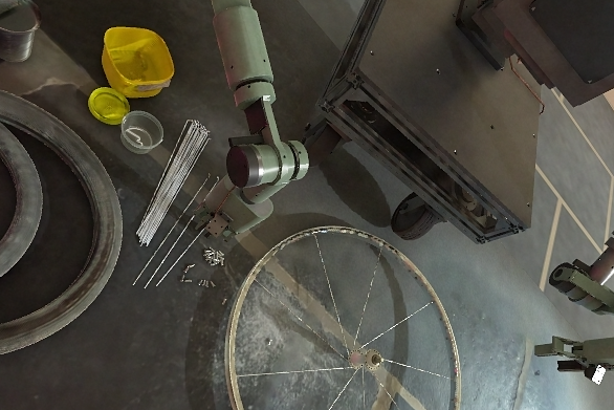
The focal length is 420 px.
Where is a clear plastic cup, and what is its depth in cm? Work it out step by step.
Pixel: (144, 133)
Edge pixels: (121, 132), (163, 132)
Size in pixels = 163 - 121 = 42 px
True size ≈ 8.1 cm
Depth = focal length * true size / size in pixels = 420 * 8.1 / 42 = 81.0 cm
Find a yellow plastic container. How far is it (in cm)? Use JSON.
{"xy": [150, 71], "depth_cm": 92.7}
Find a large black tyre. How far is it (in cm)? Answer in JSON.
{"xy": [47, 127], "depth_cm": 71.5}
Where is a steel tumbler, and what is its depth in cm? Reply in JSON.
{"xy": [8, 37], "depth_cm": 70.9}
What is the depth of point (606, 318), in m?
1.893
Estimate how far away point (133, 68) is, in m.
0.907
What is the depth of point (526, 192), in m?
0.979
